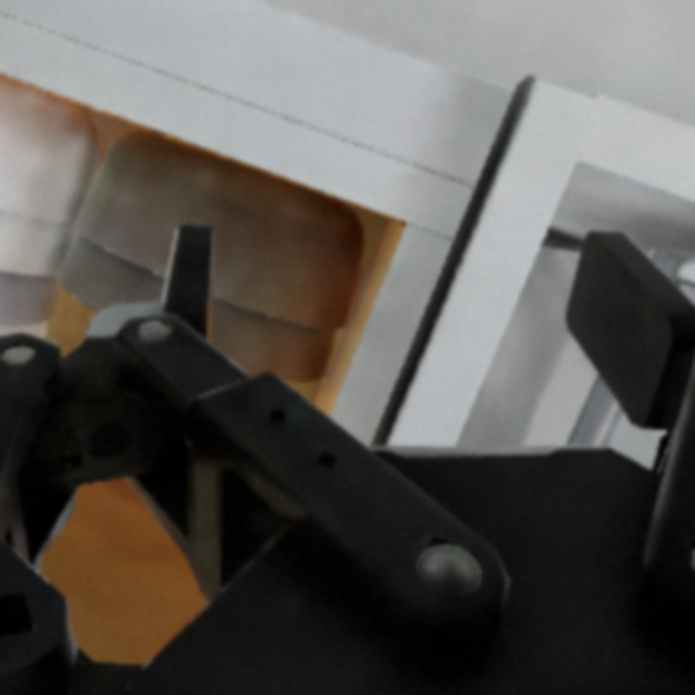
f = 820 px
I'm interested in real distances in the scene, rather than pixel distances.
The direct distance between the spot at pixel (x=36, y=581) and the spot at pixel (x=52, y=642) works out to 7 millimeters.
In the comparison between the spot at pixel (x=102, y=125) and the spot at pixel (x=52, y=642), the closer to the camera is the spot at pixel (x=52, y=642).
Along the viewing axis, the spot at pixel (x=165, y=177) lies beyond the spot at pixel (x=36, y=581) by 335 millimeters.
The estimated distance from the spot at pixel (x=379, y=642) to the spot at pixel (x=102, y=125) is 580 millimeters.
Depth-wise, of the spot at pixel (x=515, y=346) and the spot at pixel (x=334, y=656), the nearer is the spot at pixel (x=334, y=656).
